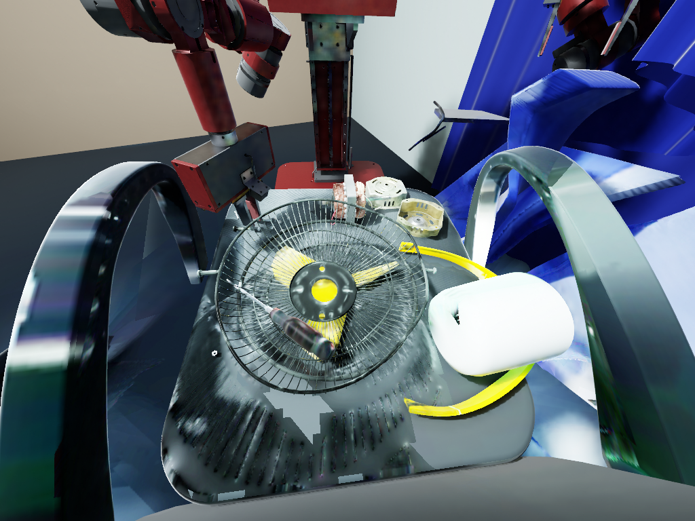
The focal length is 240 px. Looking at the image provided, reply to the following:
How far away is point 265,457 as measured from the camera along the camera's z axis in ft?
0.836

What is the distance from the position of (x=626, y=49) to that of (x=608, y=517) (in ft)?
2.570

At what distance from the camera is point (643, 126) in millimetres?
585

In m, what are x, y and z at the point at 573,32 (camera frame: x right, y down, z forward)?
(0.493, -0.499, 0.517)

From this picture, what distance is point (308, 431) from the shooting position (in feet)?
0.889

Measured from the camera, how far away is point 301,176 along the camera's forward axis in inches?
46.37

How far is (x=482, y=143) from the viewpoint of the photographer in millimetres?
1311

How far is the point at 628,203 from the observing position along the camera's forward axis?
84.1 cm

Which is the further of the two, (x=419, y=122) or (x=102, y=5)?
(x=419, y=122)

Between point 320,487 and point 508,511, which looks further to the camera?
point 320,487

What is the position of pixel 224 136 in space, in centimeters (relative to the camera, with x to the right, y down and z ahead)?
(-17.6, -17.8, 33.8)

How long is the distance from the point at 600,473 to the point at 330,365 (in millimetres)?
276

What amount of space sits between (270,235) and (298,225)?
0.267ft

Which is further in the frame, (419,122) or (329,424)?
(419,122)

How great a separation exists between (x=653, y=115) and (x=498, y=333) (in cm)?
78.3

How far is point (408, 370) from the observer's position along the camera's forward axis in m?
0.318

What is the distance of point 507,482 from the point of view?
21.6cm
